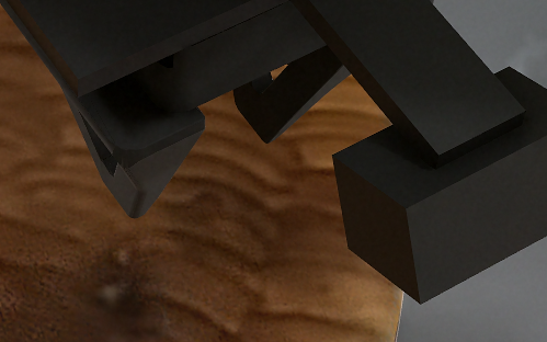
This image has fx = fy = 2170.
| straight-line distance the surface at 148,77 to the surface at 107,179 (inches) | 3.0 |
| the surface at 467,317 distance from lens (inches) | 27.6 |
| depth reading for the surface at 107,179 (inches) | 20.3 |
| measured depth of the surface at 21,211 (inches) | 22.0 |
